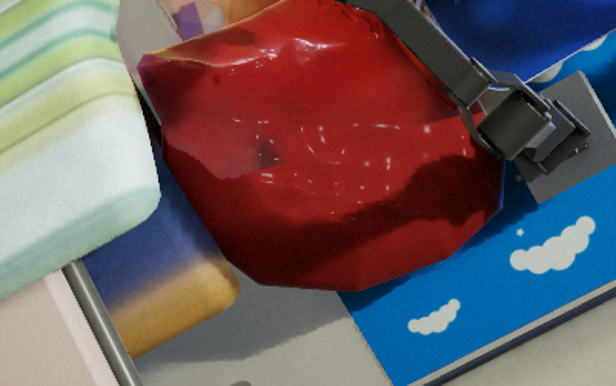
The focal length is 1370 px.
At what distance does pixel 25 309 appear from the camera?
188.5 cm

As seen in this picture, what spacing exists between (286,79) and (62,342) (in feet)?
1.618

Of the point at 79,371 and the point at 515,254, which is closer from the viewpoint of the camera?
the point at 79,371

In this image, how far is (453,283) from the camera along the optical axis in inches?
86.97

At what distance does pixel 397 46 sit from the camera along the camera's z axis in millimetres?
2047

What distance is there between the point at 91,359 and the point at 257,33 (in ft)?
1.780

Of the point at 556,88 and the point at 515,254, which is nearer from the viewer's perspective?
the point at 556,88

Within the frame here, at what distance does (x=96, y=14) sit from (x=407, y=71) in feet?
1.590

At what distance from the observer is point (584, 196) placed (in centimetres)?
215.3

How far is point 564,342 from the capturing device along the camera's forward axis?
1.743 meters

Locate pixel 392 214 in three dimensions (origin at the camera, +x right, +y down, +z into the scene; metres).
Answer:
(0.122, 0.031, 1.982)

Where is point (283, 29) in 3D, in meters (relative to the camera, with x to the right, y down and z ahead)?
(-0.037, -0.244, 2.043)

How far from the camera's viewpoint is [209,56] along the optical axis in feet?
6.574

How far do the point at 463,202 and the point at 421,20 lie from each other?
1.741ft

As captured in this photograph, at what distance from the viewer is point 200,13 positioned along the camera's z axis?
7.578ft

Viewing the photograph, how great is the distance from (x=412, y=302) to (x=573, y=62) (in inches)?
18.17

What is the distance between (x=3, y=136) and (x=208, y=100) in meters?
0.302

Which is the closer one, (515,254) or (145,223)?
(145,223)

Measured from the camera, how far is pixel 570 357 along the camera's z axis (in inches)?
59.59

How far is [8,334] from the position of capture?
1.892 meters

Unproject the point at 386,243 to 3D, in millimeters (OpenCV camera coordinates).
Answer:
(114, 74, 1993)
